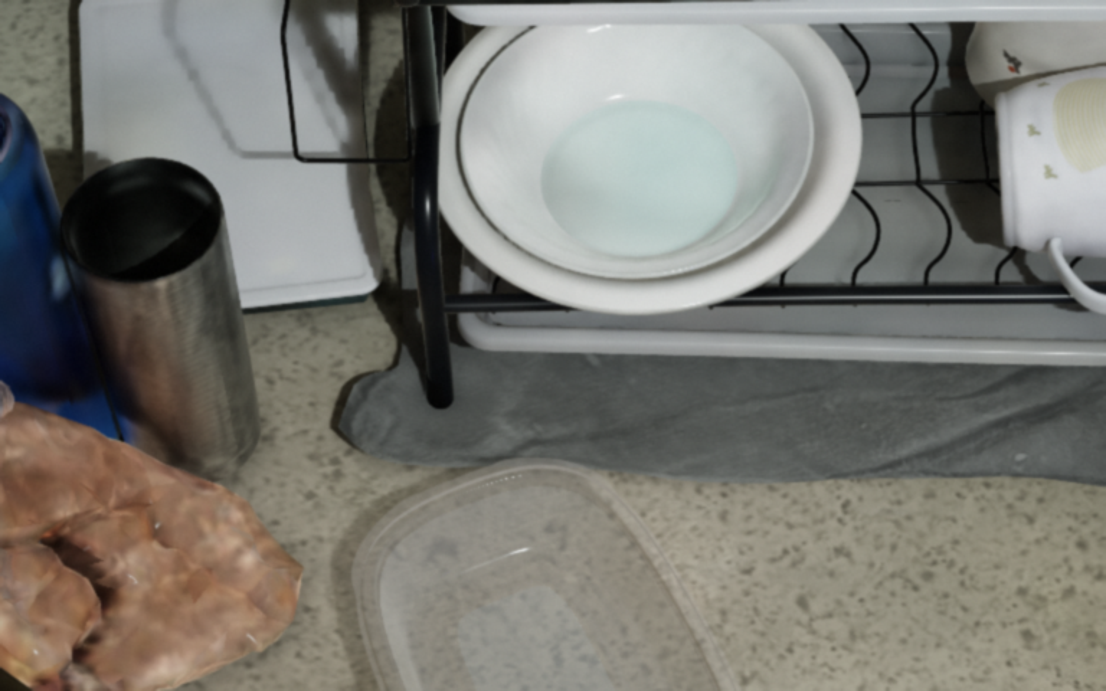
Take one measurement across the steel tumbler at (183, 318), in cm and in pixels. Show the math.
Physical span ≈ 7.6 cm
Edges: (91, 335), (241, 308)
Span in pixels = sqrt((241 - 91)^2 + (335 - 308)^2) = 152 px
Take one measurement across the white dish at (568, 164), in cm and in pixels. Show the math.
Physical span ≈ 18.3 cm
Edges: (459, 151), (811, 151)
Span in pixels = 811 - 459 = 352 px
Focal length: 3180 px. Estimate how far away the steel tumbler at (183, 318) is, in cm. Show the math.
Depth = focal length * physical span / span in pixels = 3180 * 7.6 / 152 = 159.0 cm
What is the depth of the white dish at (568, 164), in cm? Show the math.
Depth = focal length * physical span / span in pixels = 3180 * 18.3 / 352 = 165.3 cm
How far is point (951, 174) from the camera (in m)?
1.733
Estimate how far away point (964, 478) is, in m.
1.661
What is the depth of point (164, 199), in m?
1.590
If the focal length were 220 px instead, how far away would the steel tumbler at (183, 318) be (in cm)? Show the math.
Depth = focal length * physical span / span in pixels = 220 * 7.6 / 152 = 11.0 cm
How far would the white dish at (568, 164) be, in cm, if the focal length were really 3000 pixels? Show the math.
Depth = focal length * physical span / span in pixels = 3000 * 18.3 / 352 = 156.0 cm
